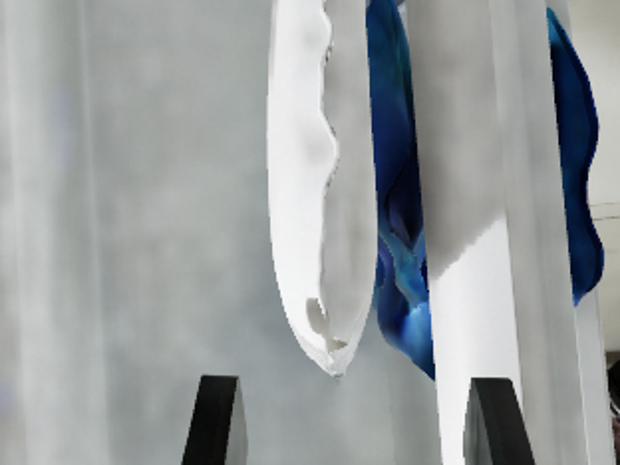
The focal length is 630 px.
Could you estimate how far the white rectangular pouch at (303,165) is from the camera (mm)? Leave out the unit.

129

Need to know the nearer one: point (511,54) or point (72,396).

point (511,54)

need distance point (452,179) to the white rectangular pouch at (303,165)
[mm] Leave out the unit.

50

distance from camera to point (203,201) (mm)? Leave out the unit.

293

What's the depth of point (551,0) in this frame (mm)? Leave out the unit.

204

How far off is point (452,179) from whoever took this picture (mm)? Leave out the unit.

161

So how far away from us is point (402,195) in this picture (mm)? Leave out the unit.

167

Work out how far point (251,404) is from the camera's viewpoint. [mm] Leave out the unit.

299

